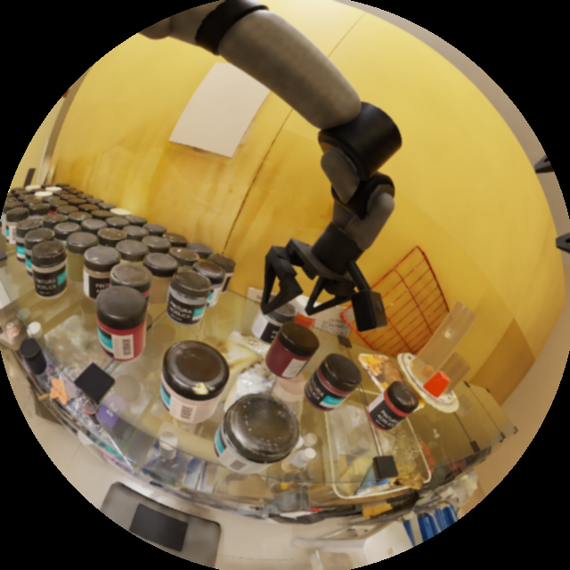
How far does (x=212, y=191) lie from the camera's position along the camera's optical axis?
17.11 inches

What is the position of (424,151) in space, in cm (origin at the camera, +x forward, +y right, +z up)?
(36.8, 37.8, 36.1)

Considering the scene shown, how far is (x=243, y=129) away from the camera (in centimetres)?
37.3

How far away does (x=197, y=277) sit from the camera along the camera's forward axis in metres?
0.316

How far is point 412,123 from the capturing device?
1.118 feet

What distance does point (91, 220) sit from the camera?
0.932ft

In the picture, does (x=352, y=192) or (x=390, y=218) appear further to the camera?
(x=390, y=218)

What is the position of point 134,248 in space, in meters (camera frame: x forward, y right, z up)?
(0.289, -0.271, 0.065)

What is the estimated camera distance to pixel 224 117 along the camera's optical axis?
1.179ft

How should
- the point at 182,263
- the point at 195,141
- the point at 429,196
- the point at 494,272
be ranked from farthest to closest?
the point at 494,272 → the point at 429,196 → the point at 195,141 → the point at 182,263

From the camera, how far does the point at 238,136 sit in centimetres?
38.0

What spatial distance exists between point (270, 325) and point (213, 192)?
0.344m

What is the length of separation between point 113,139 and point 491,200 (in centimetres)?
128.0

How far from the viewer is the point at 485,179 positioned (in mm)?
361

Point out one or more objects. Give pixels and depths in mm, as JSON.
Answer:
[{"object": "pink jar", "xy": [183, 405], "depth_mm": 149}]

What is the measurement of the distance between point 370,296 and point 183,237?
0.450m

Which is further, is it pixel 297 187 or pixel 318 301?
pixel 318 301

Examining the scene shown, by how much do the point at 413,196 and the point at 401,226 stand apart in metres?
0.093
